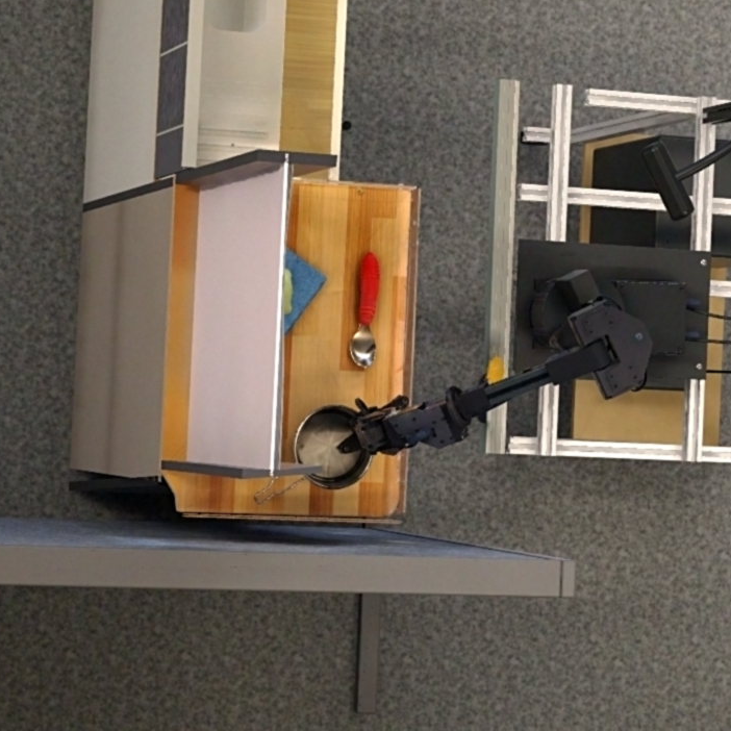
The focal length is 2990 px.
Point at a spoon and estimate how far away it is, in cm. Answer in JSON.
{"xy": [366, 341], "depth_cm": 361.0}
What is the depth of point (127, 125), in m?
3.832
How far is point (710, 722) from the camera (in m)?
4.401
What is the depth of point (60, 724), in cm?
407.5
